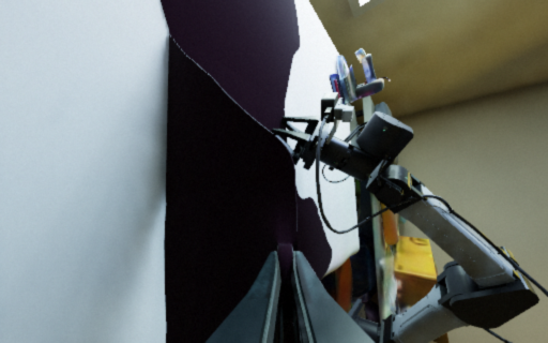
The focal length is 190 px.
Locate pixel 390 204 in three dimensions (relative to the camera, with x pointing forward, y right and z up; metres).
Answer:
(0.328, 0.204, -0.057)

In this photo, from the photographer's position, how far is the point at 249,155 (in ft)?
0.458

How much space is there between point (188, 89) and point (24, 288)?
0.201m

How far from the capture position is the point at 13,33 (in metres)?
0.143

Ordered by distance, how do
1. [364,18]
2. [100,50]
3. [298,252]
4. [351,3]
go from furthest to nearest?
[364,18] > [351,3] > [100,50] > [298,252]

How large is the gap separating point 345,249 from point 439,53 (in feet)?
4.584

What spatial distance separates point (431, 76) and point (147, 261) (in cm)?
191.8

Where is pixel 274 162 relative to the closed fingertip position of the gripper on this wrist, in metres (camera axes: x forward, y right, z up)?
(0.032, -0.005, 0.052)

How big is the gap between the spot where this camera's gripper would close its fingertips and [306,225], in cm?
37.5

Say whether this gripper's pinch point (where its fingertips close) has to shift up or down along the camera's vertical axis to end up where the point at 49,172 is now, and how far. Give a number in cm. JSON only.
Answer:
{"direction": "up", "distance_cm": 4.6}

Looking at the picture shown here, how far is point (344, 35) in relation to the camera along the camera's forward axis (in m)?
1.095

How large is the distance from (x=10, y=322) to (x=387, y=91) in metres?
1.968

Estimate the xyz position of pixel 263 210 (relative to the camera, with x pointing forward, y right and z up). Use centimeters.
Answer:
(12.2, -0.7, -2.5)

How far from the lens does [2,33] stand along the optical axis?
0.139 m

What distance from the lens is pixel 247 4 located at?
0.371 m

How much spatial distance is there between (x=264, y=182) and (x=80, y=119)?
17.8 cm

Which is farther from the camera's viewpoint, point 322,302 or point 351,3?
point 351,3

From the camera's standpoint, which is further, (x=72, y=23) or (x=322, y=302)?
(x=72, y=23)

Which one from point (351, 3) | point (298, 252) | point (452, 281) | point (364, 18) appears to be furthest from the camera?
point (364, 18)

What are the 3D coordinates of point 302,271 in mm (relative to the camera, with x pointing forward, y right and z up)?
(74, 11, -39)

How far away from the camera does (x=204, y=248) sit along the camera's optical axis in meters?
0.151

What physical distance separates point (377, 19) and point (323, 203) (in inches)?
42.76

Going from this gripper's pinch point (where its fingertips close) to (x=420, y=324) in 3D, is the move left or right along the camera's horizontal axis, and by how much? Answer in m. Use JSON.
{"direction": "right", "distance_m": 0.319}

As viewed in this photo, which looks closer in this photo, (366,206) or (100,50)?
(100,50)

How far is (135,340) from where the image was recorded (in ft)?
0.584

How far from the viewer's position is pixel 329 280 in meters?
0.972

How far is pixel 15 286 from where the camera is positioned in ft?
0.429
